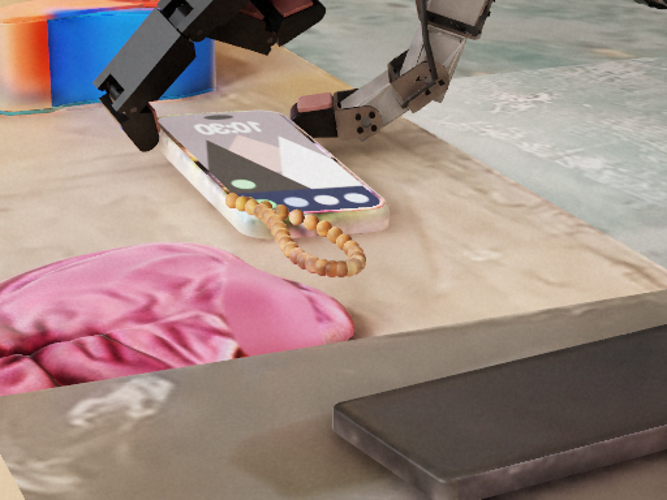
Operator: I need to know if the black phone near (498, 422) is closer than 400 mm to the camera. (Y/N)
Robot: N.
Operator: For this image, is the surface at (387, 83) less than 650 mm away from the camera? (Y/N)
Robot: N.
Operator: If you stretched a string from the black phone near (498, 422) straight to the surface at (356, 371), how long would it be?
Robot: I get 84 mm.
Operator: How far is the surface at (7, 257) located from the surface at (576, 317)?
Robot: Around 323 mm.
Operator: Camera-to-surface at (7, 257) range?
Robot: The surface at (7, 257) sits about 964 mm away.
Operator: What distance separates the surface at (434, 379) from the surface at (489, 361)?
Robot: ~47 mm
